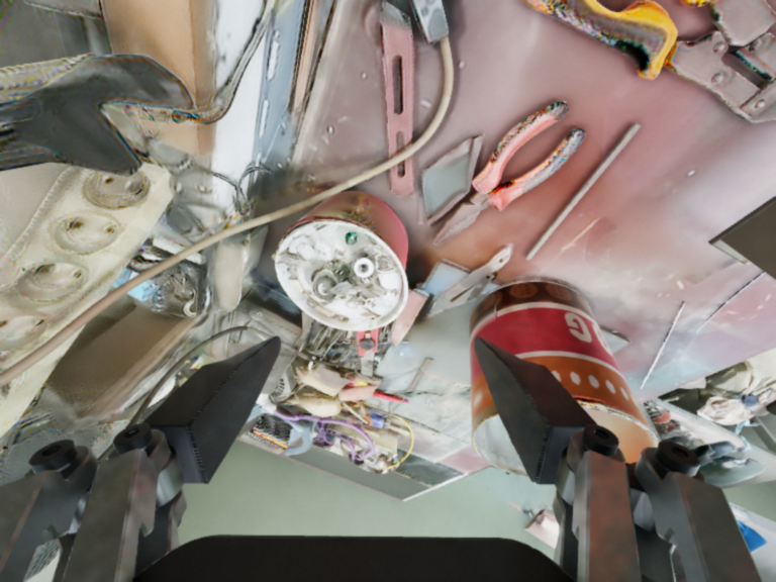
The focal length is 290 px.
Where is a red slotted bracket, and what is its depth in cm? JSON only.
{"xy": [397, 24], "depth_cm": 22.0}
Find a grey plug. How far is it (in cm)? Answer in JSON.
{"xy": [433, 18], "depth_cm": 20.7}
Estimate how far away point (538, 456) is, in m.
0.07
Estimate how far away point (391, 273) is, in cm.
27.4
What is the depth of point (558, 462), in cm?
7.4
